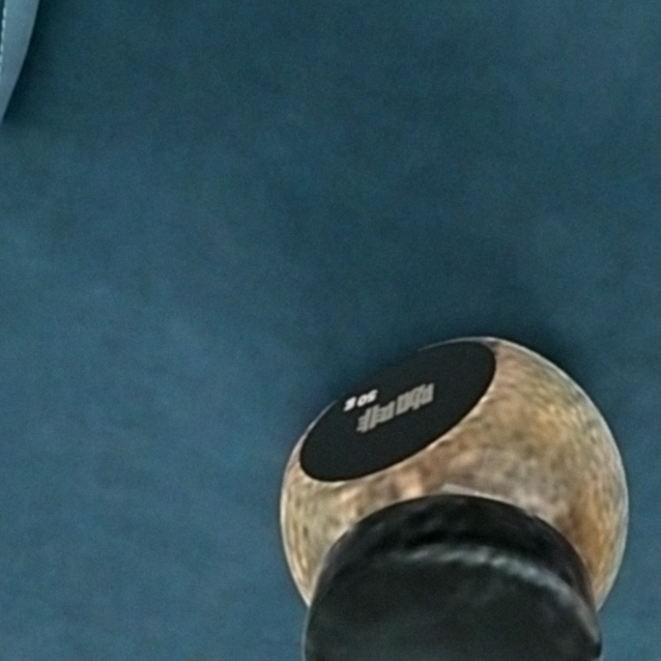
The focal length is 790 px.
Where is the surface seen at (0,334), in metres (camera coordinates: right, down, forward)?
(-0.099, 0.002, 0.258)

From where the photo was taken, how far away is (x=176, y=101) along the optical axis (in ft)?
0.728

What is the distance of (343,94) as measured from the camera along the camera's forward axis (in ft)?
0.703

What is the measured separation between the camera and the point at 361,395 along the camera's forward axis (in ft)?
0.732

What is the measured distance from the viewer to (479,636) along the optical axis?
15.7cm

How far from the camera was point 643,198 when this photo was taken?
0.211 meters

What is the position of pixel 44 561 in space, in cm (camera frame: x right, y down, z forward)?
(-10.1, 8.3, 29.4)

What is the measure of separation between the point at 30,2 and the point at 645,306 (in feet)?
0.587

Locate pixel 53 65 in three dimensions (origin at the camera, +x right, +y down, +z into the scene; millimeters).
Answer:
(-70, -67, 224)

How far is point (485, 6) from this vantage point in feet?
0.657

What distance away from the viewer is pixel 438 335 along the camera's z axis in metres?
0.237

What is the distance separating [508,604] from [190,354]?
0.442ft

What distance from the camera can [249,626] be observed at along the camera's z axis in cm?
29.4

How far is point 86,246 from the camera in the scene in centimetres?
24.2
